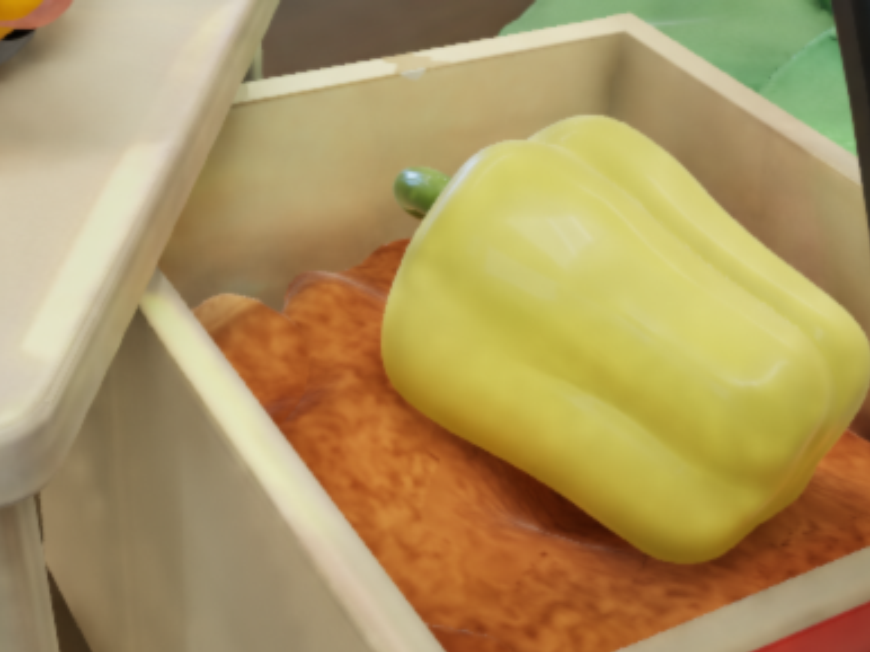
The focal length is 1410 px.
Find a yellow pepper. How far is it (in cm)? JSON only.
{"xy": [650, 389], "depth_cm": 17.1}
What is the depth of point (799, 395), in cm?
16.5
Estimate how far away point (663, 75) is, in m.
0.235
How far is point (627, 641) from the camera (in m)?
0.162
